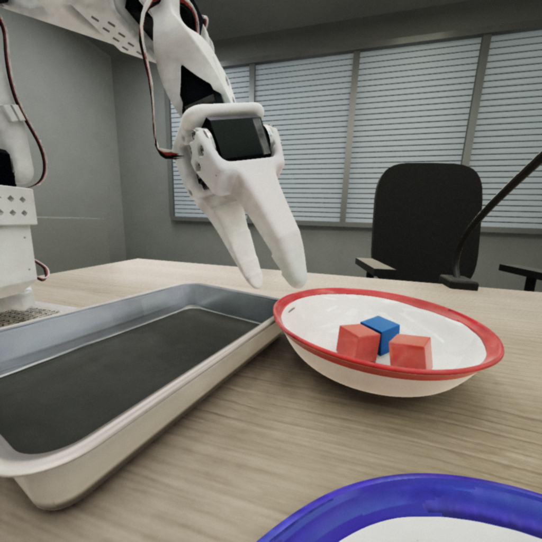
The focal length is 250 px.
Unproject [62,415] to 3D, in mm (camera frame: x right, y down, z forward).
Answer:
(-101, 70, 124)

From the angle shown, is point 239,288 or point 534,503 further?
point 239,288

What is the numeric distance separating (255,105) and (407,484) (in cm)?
16.4

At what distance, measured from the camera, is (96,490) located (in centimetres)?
9.4

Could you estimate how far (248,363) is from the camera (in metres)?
0.181

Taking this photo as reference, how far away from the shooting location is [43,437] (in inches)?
4.36

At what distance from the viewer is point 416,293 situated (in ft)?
1.252

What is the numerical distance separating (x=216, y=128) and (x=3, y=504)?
0.550ft

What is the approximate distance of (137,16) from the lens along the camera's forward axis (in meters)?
0.139

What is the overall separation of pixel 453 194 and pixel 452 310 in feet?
3.988

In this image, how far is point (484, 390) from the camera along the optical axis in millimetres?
160

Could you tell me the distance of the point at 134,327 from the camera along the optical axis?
0.225m

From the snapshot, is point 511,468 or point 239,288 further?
point 239,288

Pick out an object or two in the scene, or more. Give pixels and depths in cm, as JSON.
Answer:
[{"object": "white dish", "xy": [465, 337], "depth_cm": 17.1}, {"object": "grey tray", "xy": [106, 404], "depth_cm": 13.2}]

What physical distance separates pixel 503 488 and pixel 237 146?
0.502 feet

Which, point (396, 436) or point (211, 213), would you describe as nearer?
point (396, 436)

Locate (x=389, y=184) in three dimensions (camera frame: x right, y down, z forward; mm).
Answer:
(539, -390, 1156)

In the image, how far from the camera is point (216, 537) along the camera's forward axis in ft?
0.267
